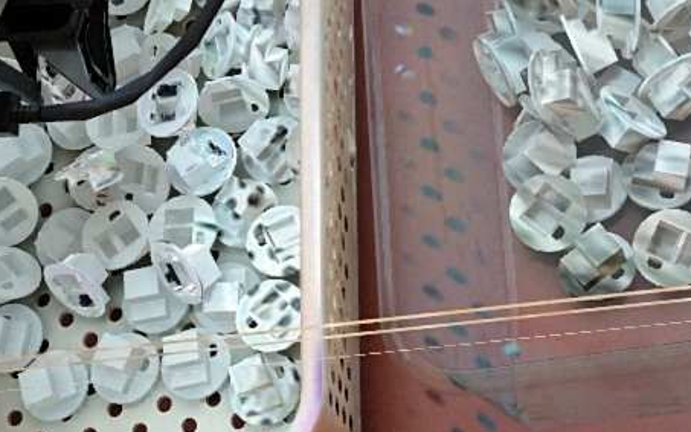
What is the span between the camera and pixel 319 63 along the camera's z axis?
0.666m

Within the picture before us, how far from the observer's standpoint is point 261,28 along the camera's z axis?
78.6cm

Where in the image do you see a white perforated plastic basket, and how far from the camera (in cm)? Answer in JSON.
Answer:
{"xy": [322, 408], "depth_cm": 61.6}

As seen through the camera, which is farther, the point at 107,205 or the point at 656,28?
the point at 107,205

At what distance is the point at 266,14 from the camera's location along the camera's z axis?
80.1 centimetres

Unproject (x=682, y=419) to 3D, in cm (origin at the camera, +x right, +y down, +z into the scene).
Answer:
(14.0, 8.4, 69.1)

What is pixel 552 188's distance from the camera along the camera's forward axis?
28.24 inches

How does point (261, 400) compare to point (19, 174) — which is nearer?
point (261, 400)

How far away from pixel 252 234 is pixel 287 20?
10.2 cm

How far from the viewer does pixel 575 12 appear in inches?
28.66

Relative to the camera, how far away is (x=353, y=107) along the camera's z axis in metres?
0.784

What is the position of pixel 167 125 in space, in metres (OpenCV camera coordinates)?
(-0.083, -0.042, 0.782)

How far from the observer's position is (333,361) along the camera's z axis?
68.7cm

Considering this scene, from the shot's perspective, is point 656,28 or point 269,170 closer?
point 656,28

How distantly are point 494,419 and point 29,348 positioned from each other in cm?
22.3

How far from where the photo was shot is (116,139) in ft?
2.609

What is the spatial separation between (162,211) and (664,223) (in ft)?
0.754

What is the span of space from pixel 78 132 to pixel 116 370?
12.5 cm
